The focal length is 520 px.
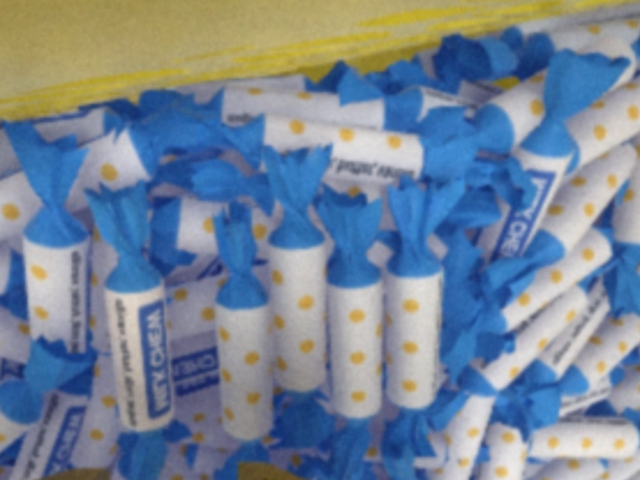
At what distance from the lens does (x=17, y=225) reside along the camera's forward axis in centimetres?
10.1

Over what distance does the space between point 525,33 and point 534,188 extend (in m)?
0.040

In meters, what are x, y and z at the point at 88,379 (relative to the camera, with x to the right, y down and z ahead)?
(-0.056, 0.034, 0.117)

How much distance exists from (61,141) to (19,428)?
62mm

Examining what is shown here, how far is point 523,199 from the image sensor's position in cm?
11.7

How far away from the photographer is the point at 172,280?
0.136 meters

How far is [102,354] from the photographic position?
0.378 feet

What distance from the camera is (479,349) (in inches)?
5.50

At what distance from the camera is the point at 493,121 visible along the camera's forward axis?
118 mm

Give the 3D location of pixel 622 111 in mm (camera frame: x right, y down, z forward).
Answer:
(67, -27, 128)

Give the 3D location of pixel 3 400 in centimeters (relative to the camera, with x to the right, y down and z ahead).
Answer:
(-6.8, 3.4, 10.2)

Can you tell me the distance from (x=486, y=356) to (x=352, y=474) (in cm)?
4.7

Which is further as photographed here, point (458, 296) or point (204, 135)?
point (458, 296)

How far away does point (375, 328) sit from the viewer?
113mm

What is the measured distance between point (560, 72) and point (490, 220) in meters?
0.031

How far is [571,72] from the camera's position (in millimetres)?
110

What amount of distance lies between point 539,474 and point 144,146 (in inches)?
6.20

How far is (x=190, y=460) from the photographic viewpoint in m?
0.126

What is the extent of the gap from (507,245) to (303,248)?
5.5 centimetres
